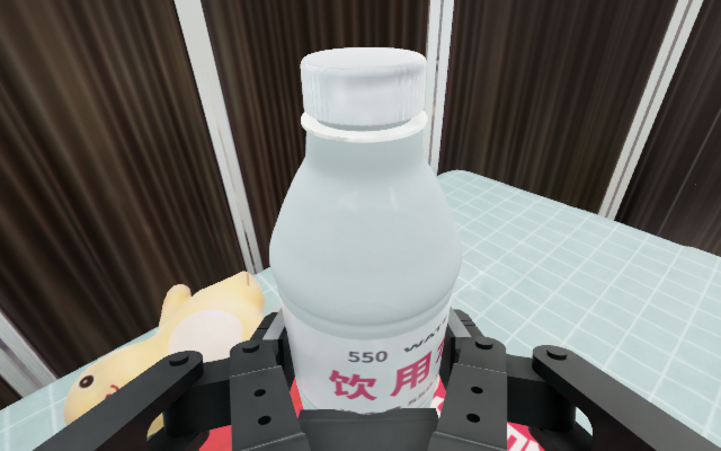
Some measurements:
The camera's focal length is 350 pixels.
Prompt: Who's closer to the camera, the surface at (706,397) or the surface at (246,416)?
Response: The surface at (246,416)

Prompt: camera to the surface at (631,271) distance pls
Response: 563 mm

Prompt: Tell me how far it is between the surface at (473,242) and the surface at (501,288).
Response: 114 mm

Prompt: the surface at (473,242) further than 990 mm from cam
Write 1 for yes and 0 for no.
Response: 0

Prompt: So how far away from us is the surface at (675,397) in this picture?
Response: 391 mm

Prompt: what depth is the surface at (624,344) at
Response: 450 mm

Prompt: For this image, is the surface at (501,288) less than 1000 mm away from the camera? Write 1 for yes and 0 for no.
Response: 1

